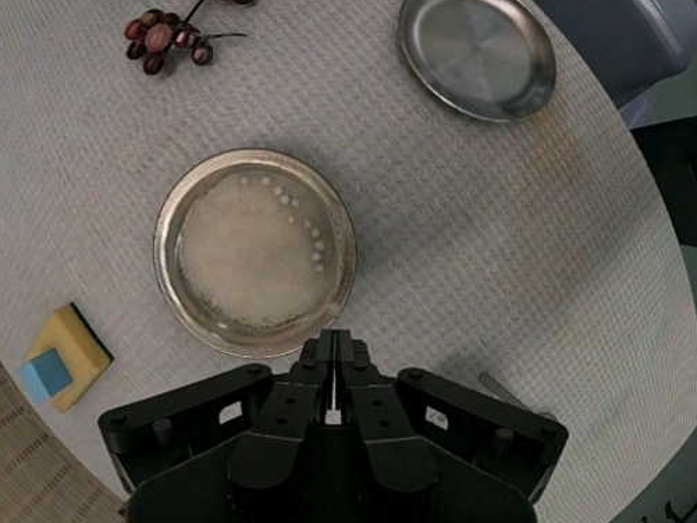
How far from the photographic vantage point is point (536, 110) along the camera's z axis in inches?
8.17

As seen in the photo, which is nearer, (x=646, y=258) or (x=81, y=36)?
(x=81, y=36)

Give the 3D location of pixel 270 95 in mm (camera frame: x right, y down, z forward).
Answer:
(-57, -122, 214)

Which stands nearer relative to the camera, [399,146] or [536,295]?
[399,146]

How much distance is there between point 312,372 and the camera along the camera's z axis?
0.103 metres

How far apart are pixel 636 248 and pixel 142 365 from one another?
491 millimetres

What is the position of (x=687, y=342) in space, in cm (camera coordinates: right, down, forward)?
(47.2, 11.4, 26.8)

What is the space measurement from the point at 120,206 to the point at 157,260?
0.083m

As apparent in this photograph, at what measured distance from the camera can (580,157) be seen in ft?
0.746

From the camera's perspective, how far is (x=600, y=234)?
23.9 cm

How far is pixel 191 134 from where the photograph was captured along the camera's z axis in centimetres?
21.6

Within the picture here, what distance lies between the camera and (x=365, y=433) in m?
0.065

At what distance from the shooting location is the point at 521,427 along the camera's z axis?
0.229ft

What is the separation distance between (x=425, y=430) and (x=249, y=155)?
0.172 meters

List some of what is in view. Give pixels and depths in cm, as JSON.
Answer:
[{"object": "steel plate", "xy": [483, 50], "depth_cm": 21.2}, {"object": "yellow sponge", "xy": [79, 356], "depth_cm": 21.2}, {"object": "steel bowl", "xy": [173, 277], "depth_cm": 19.8}]

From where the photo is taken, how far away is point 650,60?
0.230 meters

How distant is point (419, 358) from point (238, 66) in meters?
0.269
